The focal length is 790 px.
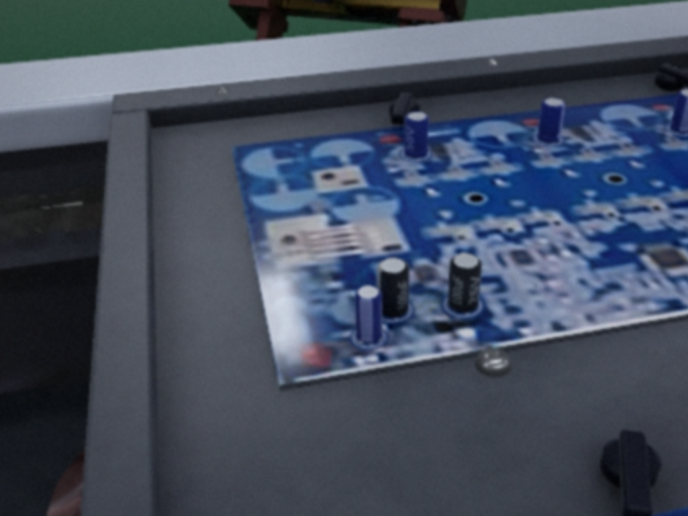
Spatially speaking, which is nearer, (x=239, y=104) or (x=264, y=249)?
(x=264, y=249)

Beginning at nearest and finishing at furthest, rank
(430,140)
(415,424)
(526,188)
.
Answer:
1. (415,424)
2. (526,188)
3. (430,140)

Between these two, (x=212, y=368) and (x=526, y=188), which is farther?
(x=526, y=188)

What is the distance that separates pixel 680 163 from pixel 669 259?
0.150 ft

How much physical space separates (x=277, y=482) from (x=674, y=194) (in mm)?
123

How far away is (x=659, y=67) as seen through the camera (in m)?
0.24

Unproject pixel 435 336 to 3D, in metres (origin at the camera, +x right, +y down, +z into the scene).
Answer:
(0.017, 0.015, 0.150)

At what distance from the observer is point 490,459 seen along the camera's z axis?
0.416ft

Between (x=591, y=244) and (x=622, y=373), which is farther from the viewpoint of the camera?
(x=591, y=244)

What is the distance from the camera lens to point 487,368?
142 millimetres

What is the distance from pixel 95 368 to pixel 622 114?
16.3 cm

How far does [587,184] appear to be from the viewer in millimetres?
194

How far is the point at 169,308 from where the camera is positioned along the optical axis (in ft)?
0.53

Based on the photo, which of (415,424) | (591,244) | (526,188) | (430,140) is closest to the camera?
(415,424)

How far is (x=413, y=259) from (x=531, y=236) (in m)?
0.03

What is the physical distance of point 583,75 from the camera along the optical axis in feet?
0.82

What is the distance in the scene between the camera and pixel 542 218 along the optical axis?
0.18 meters

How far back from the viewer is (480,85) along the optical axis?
24.5 centimetres

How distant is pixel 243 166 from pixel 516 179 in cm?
7.1

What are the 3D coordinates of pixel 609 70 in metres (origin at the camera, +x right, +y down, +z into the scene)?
(0.085, -0.060, 0.251)

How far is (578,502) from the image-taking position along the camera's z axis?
11.9 cm

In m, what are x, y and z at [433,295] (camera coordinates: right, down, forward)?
(0.018, 0.008, 0.160)

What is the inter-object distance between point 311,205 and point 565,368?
75 millimetres
